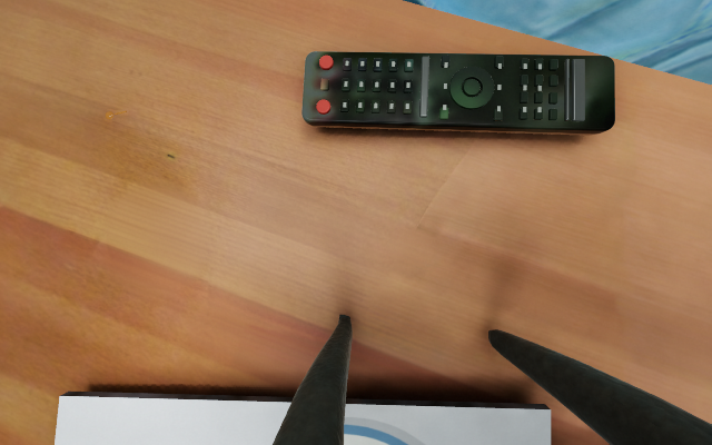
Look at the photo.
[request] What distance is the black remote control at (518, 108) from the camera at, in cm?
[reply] 11.9 cm
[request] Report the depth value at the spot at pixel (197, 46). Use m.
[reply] 0.148 m
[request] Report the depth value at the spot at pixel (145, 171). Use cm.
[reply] 14.5 cm
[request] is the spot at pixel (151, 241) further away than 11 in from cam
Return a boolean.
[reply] false
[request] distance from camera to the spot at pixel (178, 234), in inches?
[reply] 5.6 in
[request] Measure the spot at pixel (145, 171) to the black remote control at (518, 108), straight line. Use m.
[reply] 0.236 m
